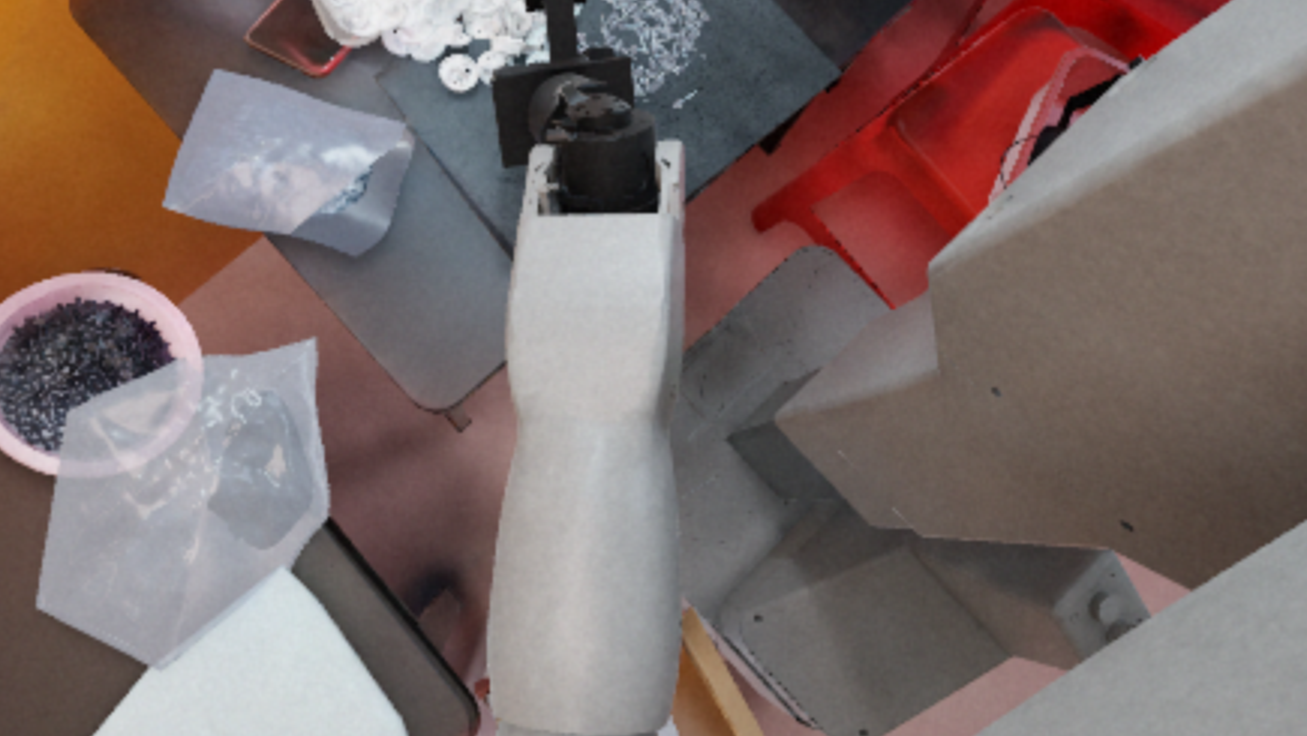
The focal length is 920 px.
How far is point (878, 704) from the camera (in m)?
1.082
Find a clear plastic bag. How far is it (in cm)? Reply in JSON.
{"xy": [235, 491], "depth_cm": 70.3}
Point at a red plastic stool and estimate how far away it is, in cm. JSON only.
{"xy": [941, 169], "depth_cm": 115.2}
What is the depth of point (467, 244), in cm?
79.1
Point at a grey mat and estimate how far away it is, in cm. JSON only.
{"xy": [737, 106], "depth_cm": 82.0}
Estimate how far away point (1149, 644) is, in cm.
25.1
